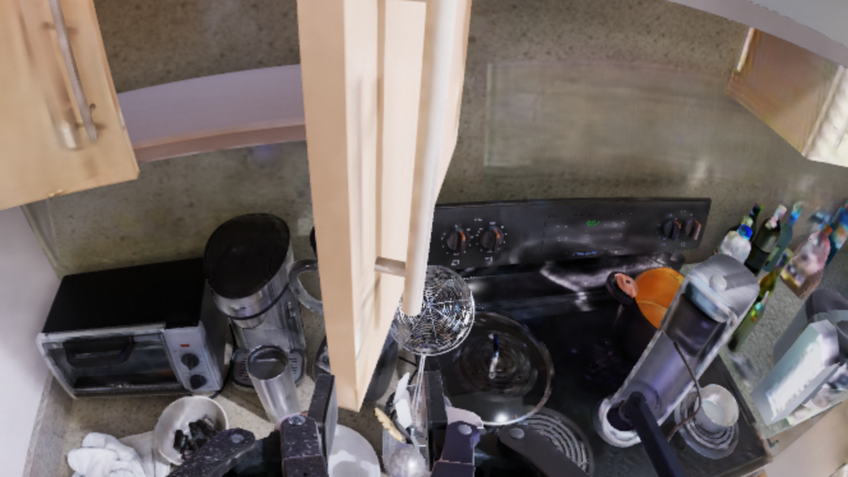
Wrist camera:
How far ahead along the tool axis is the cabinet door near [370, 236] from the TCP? Approx. 73 millimeters.
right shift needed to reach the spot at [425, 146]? Yes.
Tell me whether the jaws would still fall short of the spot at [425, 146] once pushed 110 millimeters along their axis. No.
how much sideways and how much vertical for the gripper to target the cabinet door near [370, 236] Left: 5 millimeters / up: 51 millimeters.
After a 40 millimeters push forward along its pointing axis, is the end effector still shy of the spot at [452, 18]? No.
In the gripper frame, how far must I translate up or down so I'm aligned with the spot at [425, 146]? Up: 98 millimeters.
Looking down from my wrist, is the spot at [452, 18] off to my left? No.
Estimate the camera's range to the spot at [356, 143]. Approx. 184 millimeters.
